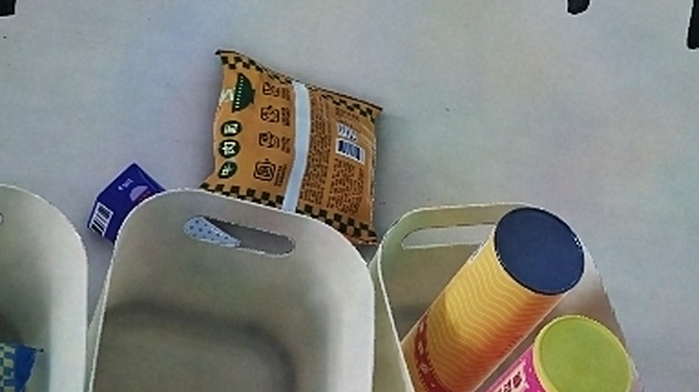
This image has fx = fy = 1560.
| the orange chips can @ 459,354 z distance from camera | 1100 millimeters |
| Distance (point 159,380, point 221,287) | 79 millimeters |
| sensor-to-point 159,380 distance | 1121 millimeters |
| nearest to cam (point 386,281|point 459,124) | Point 386,281 |
